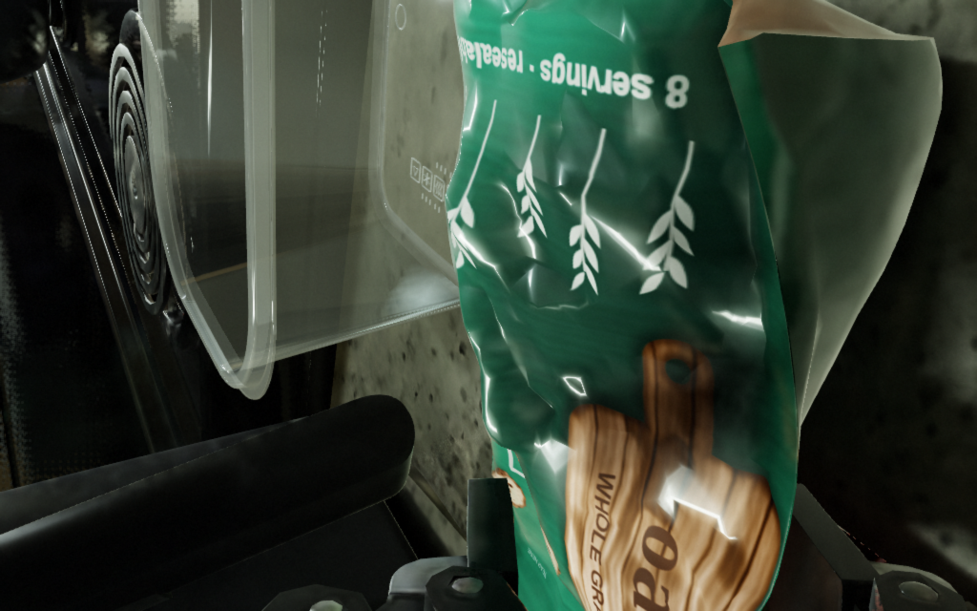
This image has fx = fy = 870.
The fingertips would draw even with the spot at x=156, y=220 after a forward move of 28.5 centimetres.
From the hand's current position, the spot at x=156, y=220 is to the left.
To aim directly at the spot at x=530, y=391, the end effector must shift, in its own camera frame, up.
Relative to the gripper, the spot at x=530, y=391 is on the left.
In the wrist camera frame, the gripper points at the spot at x=156, y=220 by going up.
In the gripper's forward direction, the gap from the tips to the spot at x=530, y=391 measures 1.5 centimetres.
The fingertips would draw even with the spot at x=584, y=586 after a forward move of 0.9 centimetres.
